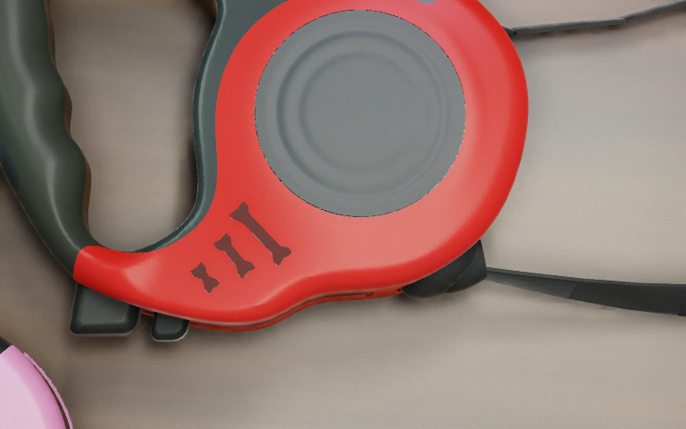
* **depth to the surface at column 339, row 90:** 412 mm.
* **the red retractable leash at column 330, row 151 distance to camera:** 409 mm.
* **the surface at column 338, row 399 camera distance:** 435 mm.
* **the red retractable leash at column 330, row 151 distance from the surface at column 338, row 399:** 62 mm.
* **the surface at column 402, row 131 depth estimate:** 411 mm.
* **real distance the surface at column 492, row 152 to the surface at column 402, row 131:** 20 mm.
